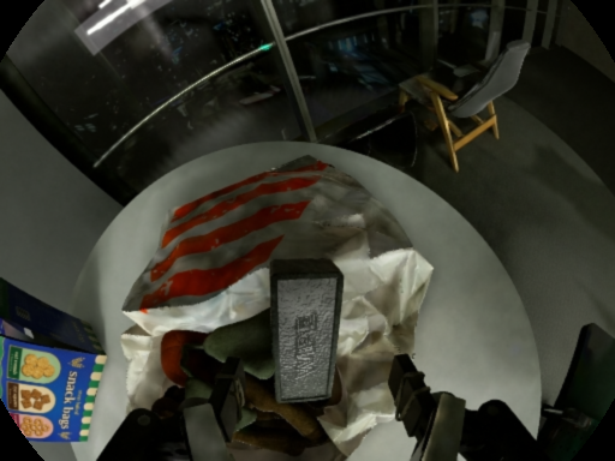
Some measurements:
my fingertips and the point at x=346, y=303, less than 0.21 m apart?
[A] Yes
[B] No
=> A
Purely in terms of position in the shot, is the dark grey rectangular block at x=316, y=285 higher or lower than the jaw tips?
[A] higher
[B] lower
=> A
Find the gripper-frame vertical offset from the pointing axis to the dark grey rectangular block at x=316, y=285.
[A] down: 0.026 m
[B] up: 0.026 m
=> B
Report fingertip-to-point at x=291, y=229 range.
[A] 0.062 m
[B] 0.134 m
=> B
